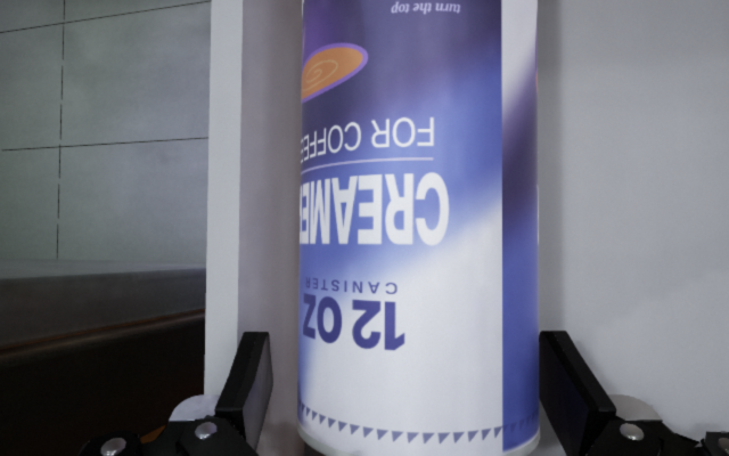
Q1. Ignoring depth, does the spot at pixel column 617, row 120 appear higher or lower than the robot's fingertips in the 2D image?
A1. higher

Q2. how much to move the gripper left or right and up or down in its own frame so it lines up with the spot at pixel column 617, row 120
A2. 3.2 inches right; 2.6 inches up

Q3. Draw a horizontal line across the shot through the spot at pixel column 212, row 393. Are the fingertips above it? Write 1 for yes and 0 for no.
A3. 1

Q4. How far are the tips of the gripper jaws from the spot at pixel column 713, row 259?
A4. about 4.4 inches

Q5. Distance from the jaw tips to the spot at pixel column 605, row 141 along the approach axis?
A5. about 1.4 inches

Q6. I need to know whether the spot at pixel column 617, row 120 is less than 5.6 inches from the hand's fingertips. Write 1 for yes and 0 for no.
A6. 1

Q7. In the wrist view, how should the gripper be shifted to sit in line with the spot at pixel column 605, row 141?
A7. 3.0 inches right; 2.3 inches up

